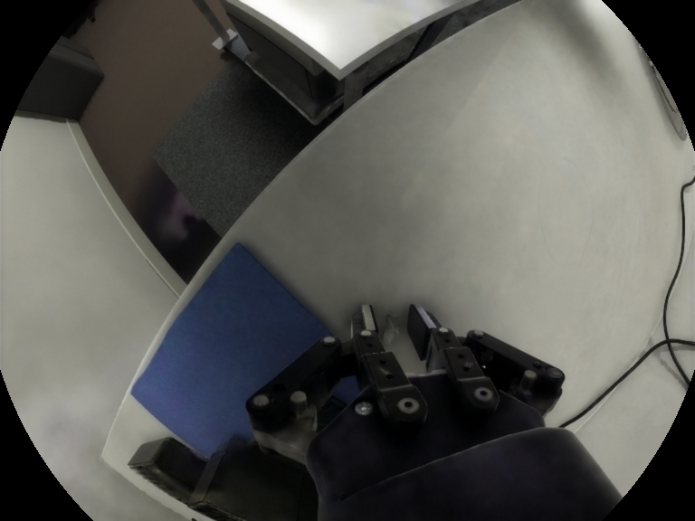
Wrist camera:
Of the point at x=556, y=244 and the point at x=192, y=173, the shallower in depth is the point at x=556, y=244.
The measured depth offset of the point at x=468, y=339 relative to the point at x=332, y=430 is 5.0 centimeters.
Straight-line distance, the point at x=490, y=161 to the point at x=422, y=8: 31.1 centimeters.
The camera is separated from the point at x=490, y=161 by 14.3 centimeters.
